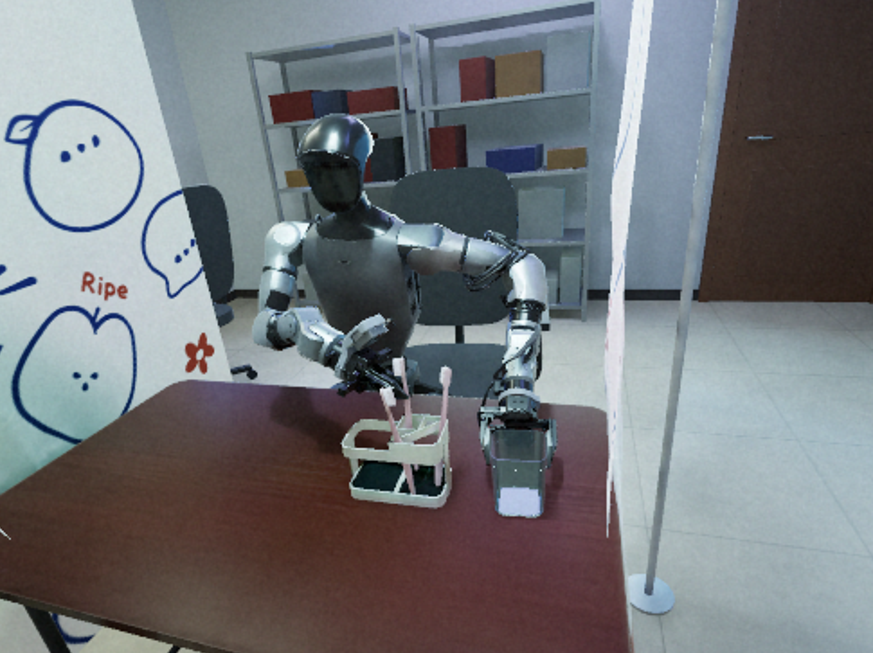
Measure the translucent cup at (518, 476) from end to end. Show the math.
Actual span ≈ 11.9 cm
Edges: (518, 429), (518, 515)
Span in pixels = 515 − 429 = 86 px
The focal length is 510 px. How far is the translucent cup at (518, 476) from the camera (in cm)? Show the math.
Depth = focal length × actual span / span in pixels = 510 × 11.9 / 86 = 70.6 cm
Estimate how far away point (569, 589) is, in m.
0.598
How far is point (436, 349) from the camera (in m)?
1.920
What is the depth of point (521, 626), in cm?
55.9
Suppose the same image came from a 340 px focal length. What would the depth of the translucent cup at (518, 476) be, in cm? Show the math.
Depth = focal length × actual span / span in pixels = 340 × 11.9 / 86 = 47.0 cm
